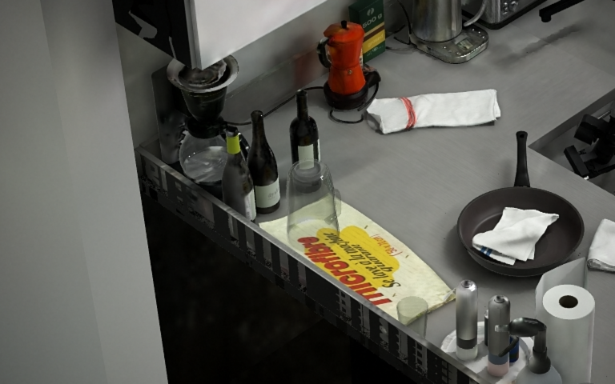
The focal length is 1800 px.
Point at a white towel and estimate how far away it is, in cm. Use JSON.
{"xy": [383, 111], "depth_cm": 494.1}
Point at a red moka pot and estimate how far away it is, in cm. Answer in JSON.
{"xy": [346, 41], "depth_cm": 484.2}
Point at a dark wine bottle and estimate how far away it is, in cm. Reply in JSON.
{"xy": [305, 142], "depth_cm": 458.8}
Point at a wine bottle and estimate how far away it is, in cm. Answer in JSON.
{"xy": [239, 183], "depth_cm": 450.4}
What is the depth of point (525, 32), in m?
5.21
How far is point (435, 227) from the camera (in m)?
4.57
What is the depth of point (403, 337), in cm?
418.4
